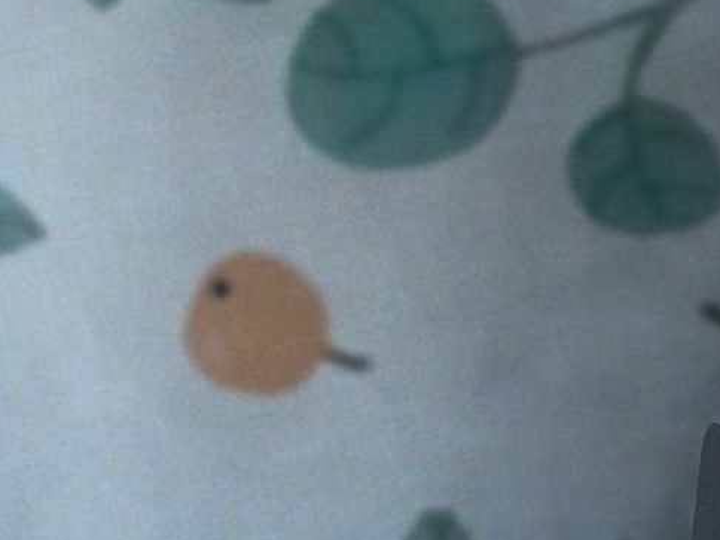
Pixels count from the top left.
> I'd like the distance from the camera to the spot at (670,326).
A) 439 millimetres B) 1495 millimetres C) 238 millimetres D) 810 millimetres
C)
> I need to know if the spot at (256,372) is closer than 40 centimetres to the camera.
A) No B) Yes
B)
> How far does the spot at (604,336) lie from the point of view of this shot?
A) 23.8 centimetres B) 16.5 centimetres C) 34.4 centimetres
A)
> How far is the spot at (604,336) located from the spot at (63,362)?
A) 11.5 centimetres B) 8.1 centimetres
B)
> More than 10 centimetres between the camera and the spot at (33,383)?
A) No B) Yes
B)
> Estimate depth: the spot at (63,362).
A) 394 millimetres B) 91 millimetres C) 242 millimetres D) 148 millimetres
C)
